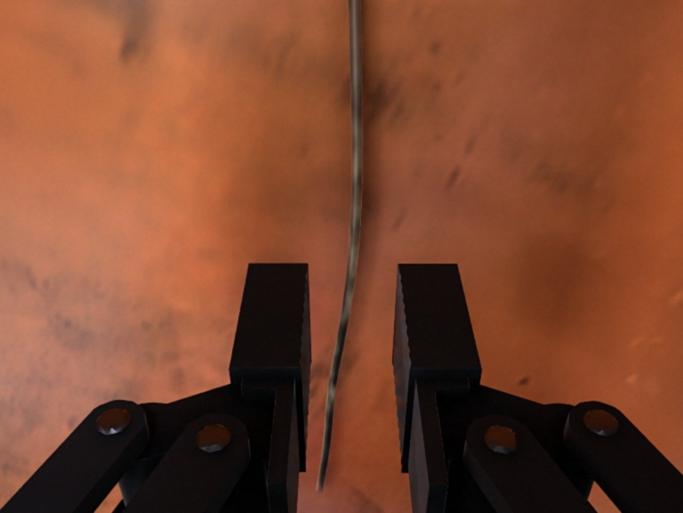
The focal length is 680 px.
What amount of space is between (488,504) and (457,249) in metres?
0.065

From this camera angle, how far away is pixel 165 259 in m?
0.133

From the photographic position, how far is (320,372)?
150mm

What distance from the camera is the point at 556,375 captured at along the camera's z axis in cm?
15.1

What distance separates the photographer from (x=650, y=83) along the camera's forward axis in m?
0.112

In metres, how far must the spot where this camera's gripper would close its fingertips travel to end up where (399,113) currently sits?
0.037

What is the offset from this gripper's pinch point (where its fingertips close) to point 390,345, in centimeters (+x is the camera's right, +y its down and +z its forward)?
(0.9, 1.2, 4.9)

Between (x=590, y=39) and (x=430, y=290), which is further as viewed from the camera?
(x=590, y=39)

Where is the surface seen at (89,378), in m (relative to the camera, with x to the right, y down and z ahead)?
(-0.056, 0.027, 0.151)

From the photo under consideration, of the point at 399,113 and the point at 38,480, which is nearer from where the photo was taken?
the point at 38,480

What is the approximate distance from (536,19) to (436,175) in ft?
0.100

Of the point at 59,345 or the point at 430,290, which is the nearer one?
the point at 430,290

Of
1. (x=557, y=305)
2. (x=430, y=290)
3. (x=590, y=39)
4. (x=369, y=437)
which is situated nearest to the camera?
(x=430, y=290)

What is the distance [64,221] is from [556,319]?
9.9cm

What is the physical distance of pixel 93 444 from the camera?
0.066 meters

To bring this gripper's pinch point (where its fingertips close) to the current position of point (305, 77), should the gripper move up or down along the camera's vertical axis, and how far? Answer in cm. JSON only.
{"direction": "up", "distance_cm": 3.6}

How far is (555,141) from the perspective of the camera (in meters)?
0.118

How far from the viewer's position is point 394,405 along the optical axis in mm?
156

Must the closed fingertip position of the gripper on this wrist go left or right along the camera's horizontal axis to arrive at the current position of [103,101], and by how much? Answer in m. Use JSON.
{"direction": "left", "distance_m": 0.041}

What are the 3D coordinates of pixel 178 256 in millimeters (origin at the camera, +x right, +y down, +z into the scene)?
(-32, 0, 132)

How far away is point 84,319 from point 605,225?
0.345 ft

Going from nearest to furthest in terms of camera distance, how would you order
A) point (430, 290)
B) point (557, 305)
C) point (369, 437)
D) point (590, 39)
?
point (430, 290) → point (590, 39) → point (557, 305) → point (369, 437)

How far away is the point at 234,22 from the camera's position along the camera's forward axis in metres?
0.106

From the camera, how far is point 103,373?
150 mm

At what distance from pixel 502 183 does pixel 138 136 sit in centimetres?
6.4

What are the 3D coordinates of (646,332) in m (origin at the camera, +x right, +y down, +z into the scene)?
(0.064, 0.016, 0.144)

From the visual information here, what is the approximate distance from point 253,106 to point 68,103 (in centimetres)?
3.1
